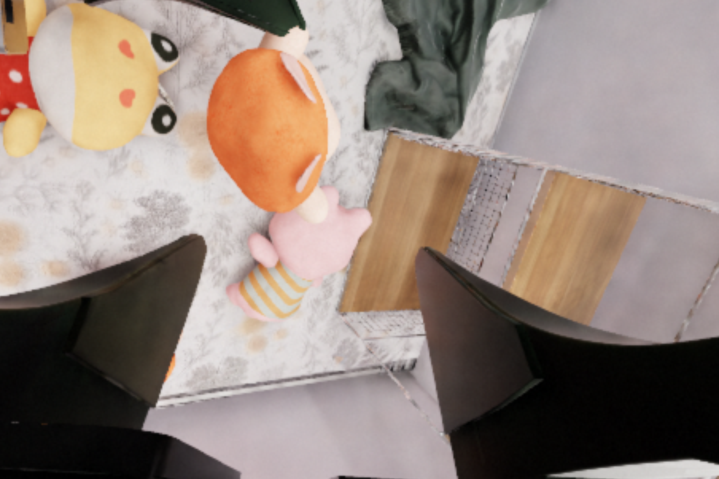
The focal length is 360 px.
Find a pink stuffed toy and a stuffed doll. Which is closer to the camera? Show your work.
Pink stuffed toy: at (304, 264), depth ~ 44.4 cm
Stuffed doll: at (269, 155), depth ~ 19.1 cm
Compare the depths: 19.1 < 44.4
Closer to the camera: stuffed doll
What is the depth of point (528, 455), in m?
0.075
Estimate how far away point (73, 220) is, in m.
0.388
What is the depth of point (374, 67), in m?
0.480
